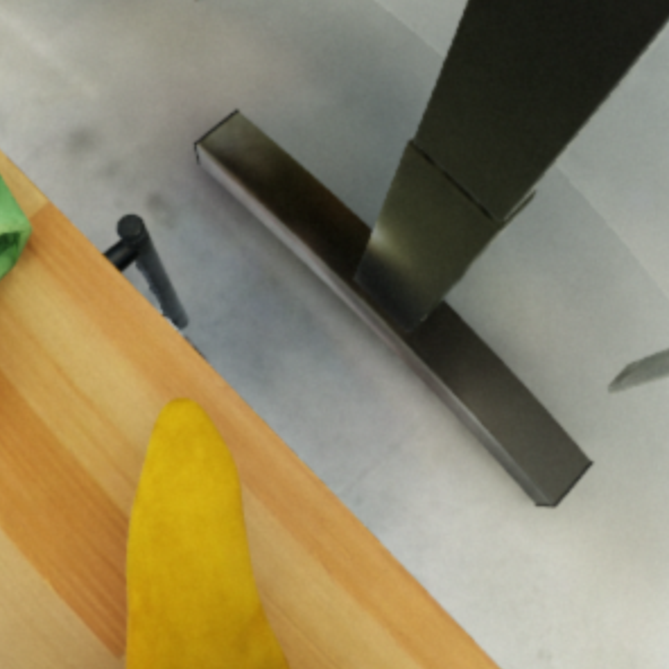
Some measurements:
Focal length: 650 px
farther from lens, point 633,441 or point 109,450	Point 633,441
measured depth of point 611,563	74.8 centimeters
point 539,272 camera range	82.5 centimeters
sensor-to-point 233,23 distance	87.0 centimeters
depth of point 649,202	87.5 centimeters
